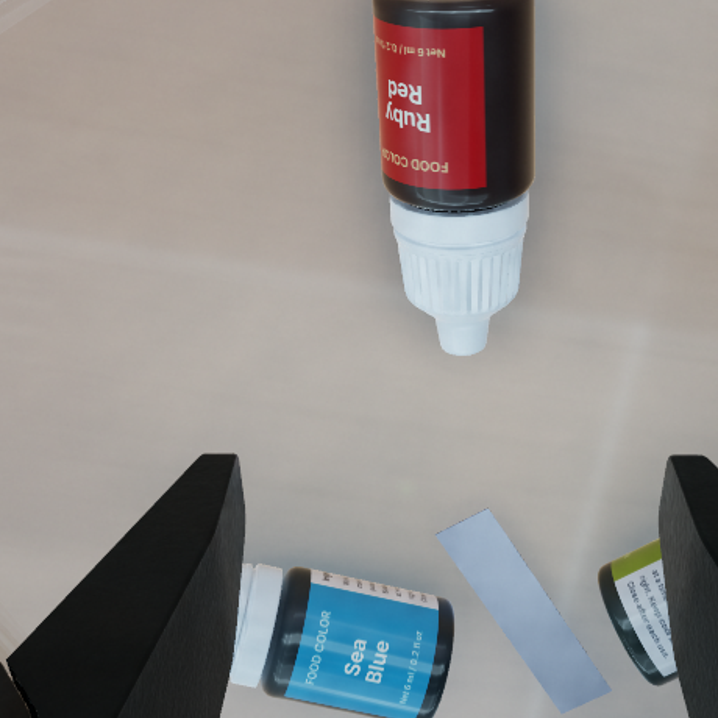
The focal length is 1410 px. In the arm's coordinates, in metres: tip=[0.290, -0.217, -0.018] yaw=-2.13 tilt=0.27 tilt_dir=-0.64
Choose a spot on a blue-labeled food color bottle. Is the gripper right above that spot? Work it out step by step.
Blue-labeled food color bottle: at (302, 612)
Where the gripper would land: (437, 284)
Gap right in the picture ≈ -0.018 m
Gap up in the picture ≈ -0.050 m
Picture right, in the arm's axes = (cos(yaw), sin(yaw)) = (cos(-2.13), sin(-2.13)) = (-0.531, -0.848)
Picture up, in the arm's axes = (-sin(yaw), cos(yaw)) = (0.848, -0.531)
Move = gap right × picture right + gap up × picture up = -0.018 × (-0.531, -0.848) + (-0.050) × (0.848, -0.531) = (-0.033, 0.042) m
Goal = tip + move = (0.290, -0.217) + (-0.033, 0.042) = (0.257, -0.175) m
Distance to move = √((-0.033)² + 0.042²) = 0.053 m
Lined up (within 0.02 m)? 0.053 ≥ 0.02, so no
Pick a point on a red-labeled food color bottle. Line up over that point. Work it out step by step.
Red-labeled food color bottle: at (445, 46)
Where the gripper would land: (437, 284)
Gap right in the picture ≈ 0.001 m
Gap up in the picture ≈ 0.030 m
Picture right, in the arm's axes = (cos(yaw), sin(yaw)) = (cos(-2.13), sin(-2.13)) = (-0.531, -0.848)
Picture up, in the arm's axes = (-sin(yaw), cos(yaw)) = (0.848, -0.531)
Move = gap right × picture right + gap up × picture up = 0.001 × (-0.531, -0.848) + 0.030 × (0.848, -0.531) = (0.025, -0.017) m
Goal = tip + move = (0.290, -0.217) + (0.025, -0.017) = (0.315, -0.234) m
Distance to move = √(0.025² + (-0.017)²) = 0.030 m
Already lined up (within 0.02 m)? 0.030 ≥ 0.02, so no
